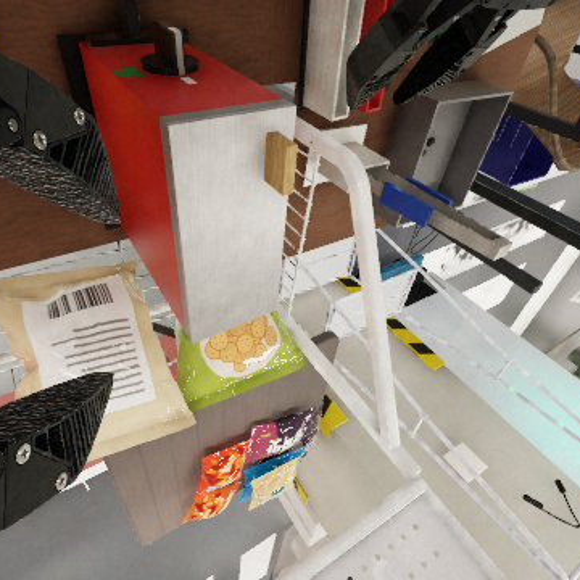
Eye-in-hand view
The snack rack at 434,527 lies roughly 36.8cm from the fingertips.
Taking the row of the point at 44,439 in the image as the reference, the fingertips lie above it.
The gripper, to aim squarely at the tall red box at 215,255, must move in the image up.
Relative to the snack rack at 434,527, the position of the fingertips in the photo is higher.
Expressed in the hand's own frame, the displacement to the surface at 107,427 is 9.4cm to the left, 11.9cm down and 17.4cm forward.
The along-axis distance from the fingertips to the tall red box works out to 6.3cm.
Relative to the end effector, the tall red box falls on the right.
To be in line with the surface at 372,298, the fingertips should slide 15.6cm to the right.
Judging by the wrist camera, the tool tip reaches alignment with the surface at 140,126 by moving up.
